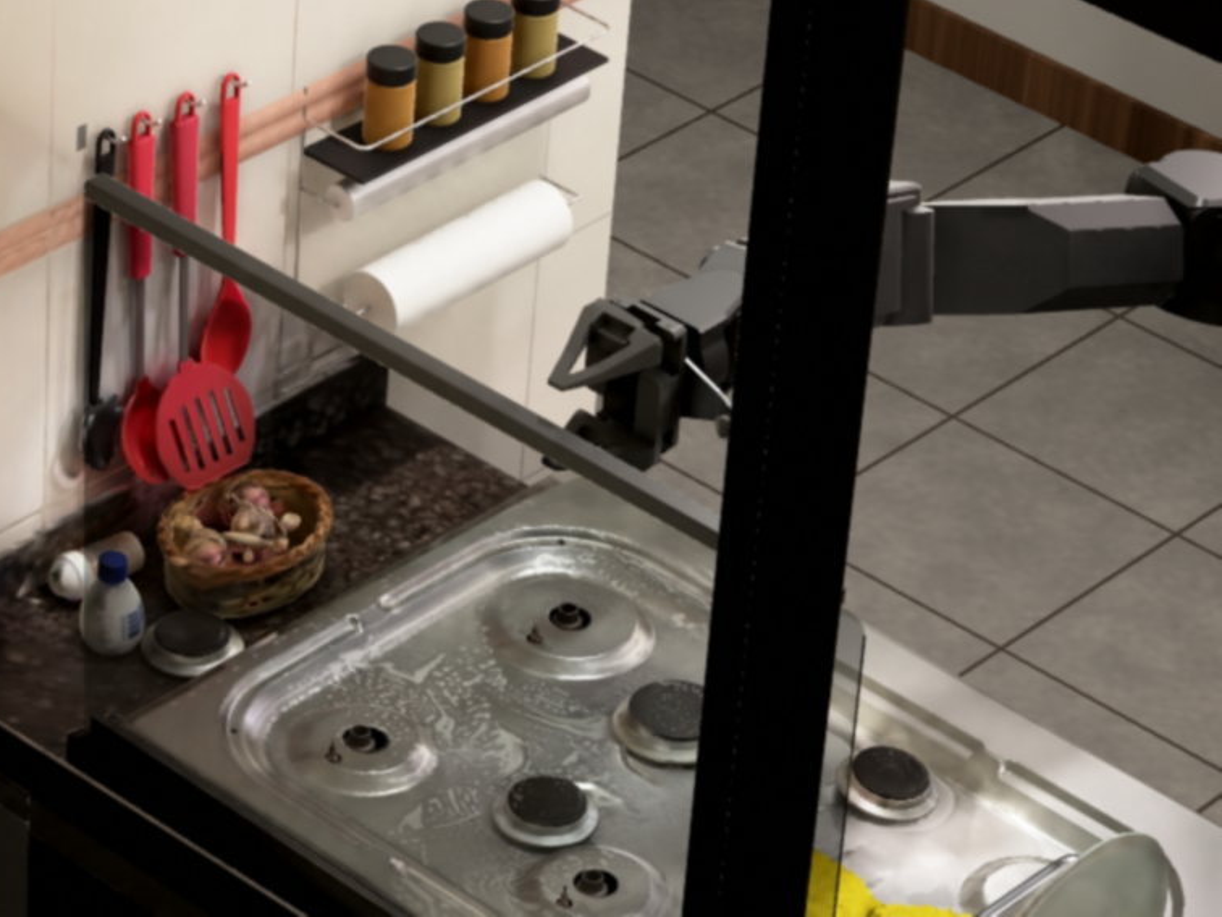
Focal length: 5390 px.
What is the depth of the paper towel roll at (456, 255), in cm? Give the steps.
Actual size: about 6.4 cm
Endpoints: (441, 226), (475, 292)
Size in the image = sqrt((475 - 441)^2 + (292 - 226)^2) = 74 px
Depth = focal length * actual size / size in the image = 5390 * 6.4 / 74 = 466.2 cm
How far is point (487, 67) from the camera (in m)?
4.567
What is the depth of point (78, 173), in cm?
430.8
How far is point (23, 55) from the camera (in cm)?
419.7
